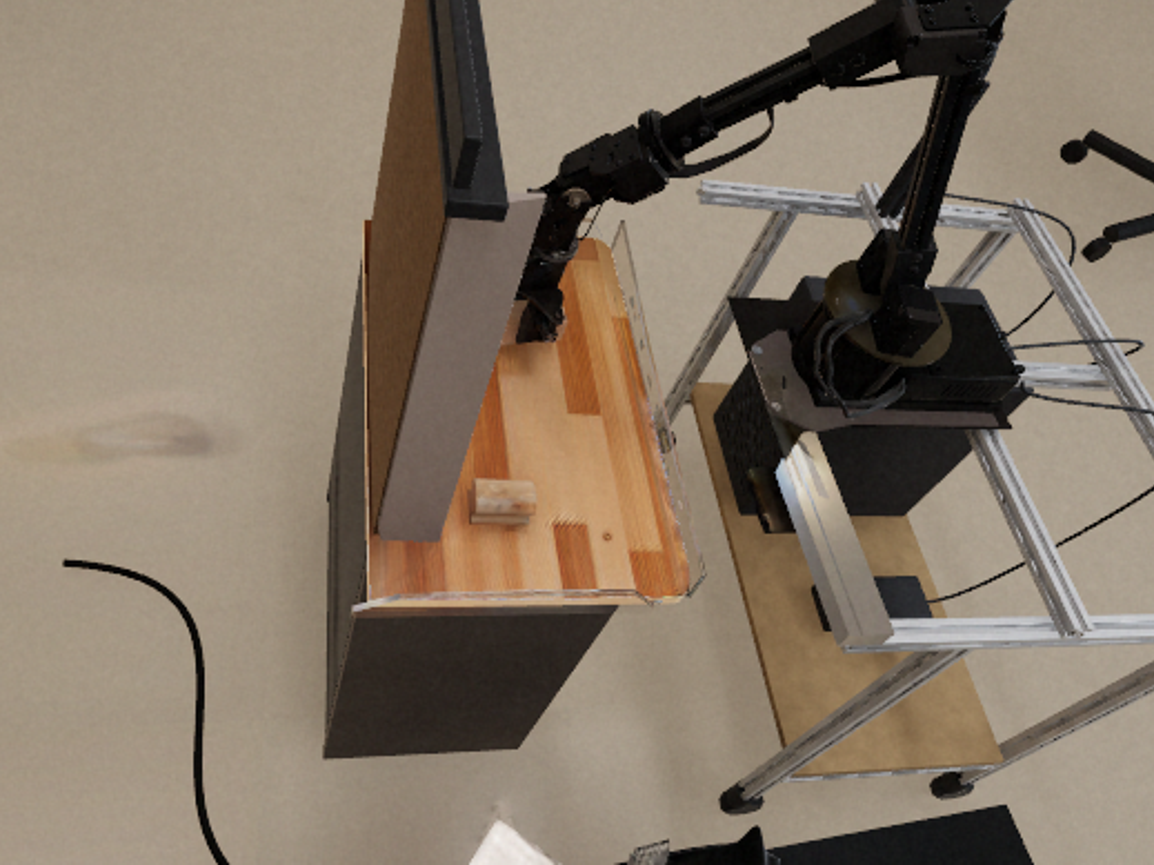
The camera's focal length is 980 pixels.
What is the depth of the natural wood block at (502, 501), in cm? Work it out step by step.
Actual span ~ 5.4 cm
Endpoints: (467, 500), (535, 503)
Span in the image = sqrt((535 - 467)**2 + (503 - 500)**2) = 68 px
Distance from the camera = focal length * actual span / span in the image = 980 * 5.4 / 68 = 77.8 cm
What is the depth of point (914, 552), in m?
1.323
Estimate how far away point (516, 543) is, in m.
0.778
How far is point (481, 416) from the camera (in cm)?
84.7
